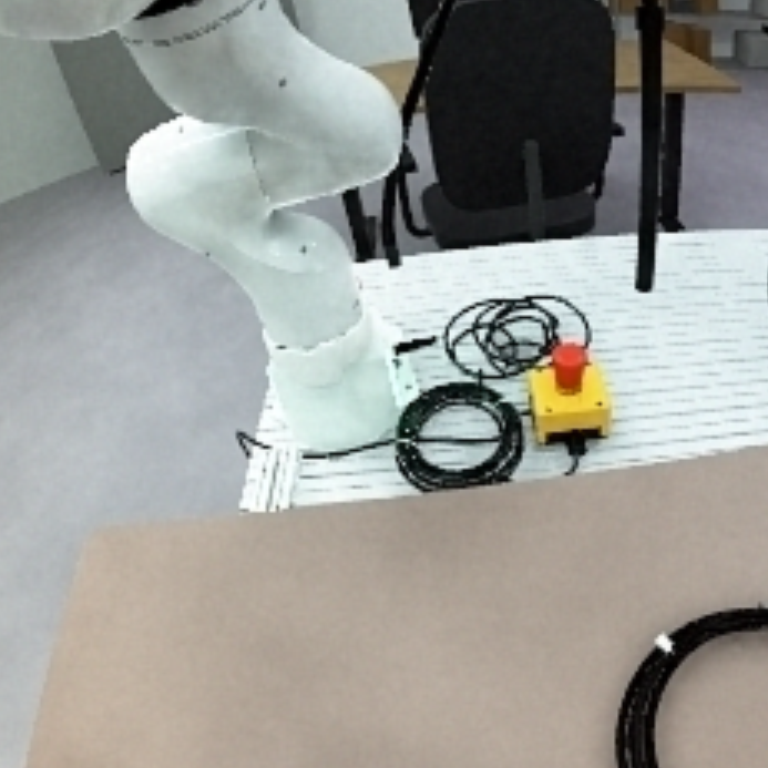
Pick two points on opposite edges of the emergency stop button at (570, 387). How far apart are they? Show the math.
Real span ≈ 11.6 cm
Edges: (570, 343), (570, 455)
Span in pixels = 455 - 343 = 112 px
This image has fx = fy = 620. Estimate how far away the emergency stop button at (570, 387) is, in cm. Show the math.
Distance from the camera = focal length * real span / span in pixels = 620 * 11.6 / 112 = 64.2 cm
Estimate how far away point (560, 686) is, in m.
0.36
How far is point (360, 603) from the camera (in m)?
0.42
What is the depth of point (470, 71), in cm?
117.4
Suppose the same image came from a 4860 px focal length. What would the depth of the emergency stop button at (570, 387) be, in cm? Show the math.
Distance from the camera = focal length * real span / span in pixels = 4860 * 11.6 / 112 = 503.4 cm
